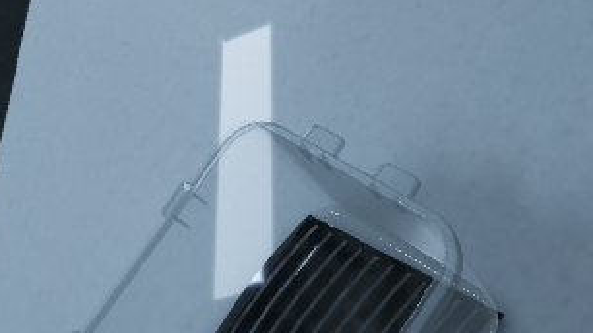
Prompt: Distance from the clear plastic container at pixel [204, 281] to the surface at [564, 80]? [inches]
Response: about 7.2 inches

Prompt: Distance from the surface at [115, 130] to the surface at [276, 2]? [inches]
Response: about 4.9 inches

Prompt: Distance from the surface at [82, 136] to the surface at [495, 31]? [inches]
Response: about 10.4 inches

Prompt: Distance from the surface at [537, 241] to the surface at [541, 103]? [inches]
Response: about 2.6 inches

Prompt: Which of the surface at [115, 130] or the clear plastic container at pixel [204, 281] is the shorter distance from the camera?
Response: the clear plastic container at pixel [204, 281]

